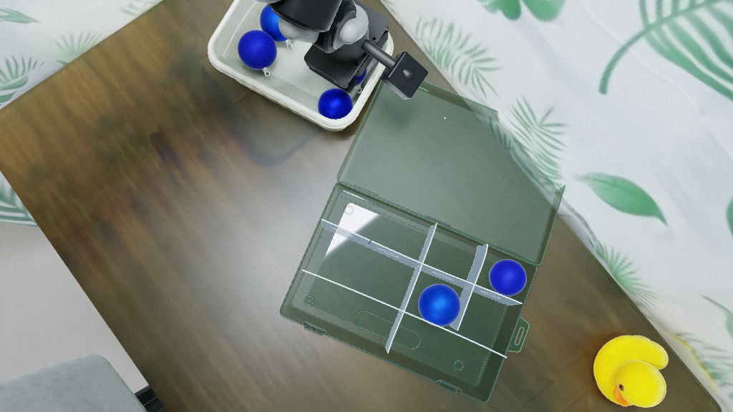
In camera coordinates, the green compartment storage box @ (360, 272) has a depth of 65.0 cm.
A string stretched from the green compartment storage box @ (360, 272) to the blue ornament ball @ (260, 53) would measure 33.9 cm.
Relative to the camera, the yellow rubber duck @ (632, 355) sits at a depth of 60.4 cm.
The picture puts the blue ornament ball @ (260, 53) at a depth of 63.9 cm.
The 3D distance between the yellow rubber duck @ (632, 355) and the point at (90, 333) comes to 139.1 cm.
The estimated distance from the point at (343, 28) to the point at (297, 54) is 25.2 cm.
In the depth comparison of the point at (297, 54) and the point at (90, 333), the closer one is the point at (297, 54).
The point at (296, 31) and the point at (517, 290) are 42.6 cm apart.
